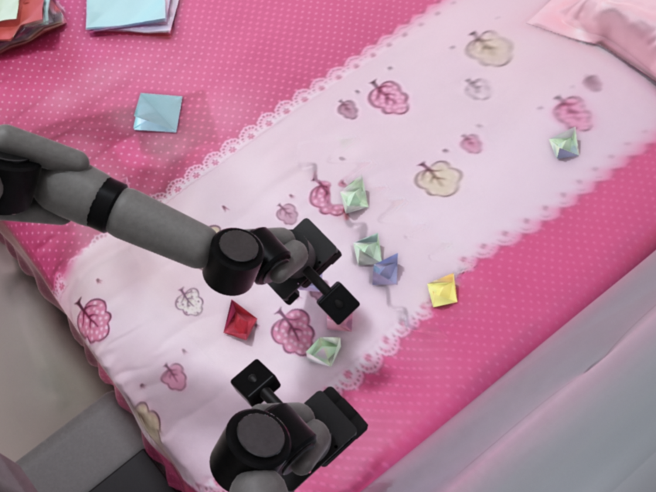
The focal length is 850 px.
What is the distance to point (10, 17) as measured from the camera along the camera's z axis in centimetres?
147.9

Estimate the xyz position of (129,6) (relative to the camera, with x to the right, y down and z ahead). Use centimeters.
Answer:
(-35.7, -43.2, 153.5)

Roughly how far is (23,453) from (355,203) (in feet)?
2.837

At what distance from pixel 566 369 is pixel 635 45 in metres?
0.724

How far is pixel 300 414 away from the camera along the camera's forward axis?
2.917 ft

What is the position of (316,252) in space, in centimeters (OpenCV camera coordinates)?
(-1.6, 0.9, 115.4)

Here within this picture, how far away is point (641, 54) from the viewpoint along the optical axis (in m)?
1.458

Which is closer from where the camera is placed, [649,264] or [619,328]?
[619,328]

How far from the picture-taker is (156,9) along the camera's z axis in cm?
152.8

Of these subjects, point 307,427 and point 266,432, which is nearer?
point 266,432

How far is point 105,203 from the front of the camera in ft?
3.198

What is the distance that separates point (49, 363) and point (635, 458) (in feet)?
4.699

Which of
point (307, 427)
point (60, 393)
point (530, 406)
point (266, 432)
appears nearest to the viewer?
point (266, 432)

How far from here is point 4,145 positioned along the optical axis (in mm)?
937

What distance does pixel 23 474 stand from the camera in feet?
3.481

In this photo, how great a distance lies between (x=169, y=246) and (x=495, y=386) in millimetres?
480

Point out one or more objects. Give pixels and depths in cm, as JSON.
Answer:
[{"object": "light blue paper sheet", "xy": [106, 6], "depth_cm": 153.7}, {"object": "light blue folded paper", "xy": [159, 115], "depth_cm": 144.6}, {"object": "green paper boat", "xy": [362, 248], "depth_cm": 132.6}, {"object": "red paper boat", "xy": [235, 326], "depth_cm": 126.5}, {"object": "lavender paper boat", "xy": [383, 274], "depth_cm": 128.6}, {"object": "yellow paper boat", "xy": [439, 292], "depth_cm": 126.3}]

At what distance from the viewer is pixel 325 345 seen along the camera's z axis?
1.245 meters
